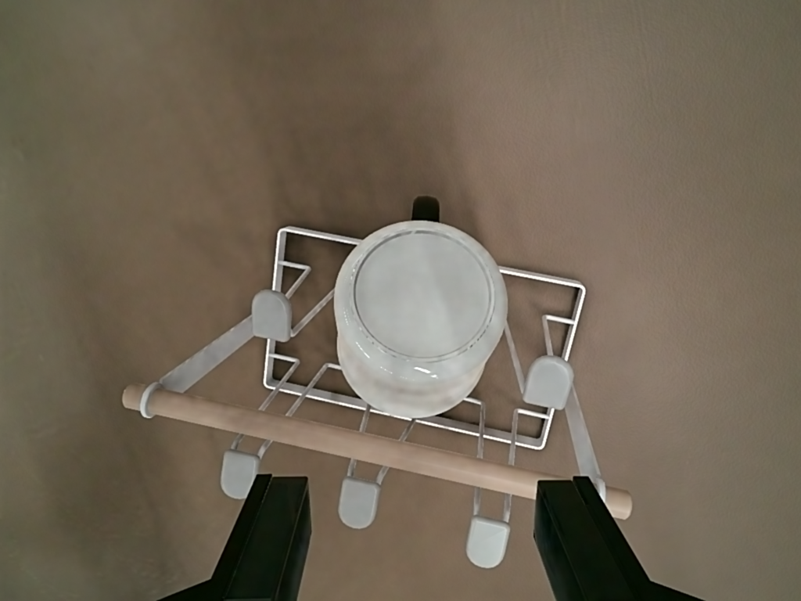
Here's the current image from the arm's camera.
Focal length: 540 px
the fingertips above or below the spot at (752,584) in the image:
above
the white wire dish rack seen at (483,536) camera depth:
27.3 centimetres
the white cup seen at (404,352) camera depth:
24.7 centimetres
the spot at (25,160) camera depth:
43.4 centimetres
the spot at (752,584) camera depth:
42.3 centimetres
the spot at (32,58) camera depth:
41.1 centimetres
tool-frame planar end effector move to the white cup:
0.5 centimetres to the left, then 1.4 centimetres up
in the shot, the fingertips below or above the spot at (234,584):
above
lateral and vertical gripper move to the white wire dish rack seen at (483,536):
3.6 centimetres to the right, then 8.6 centimetres down
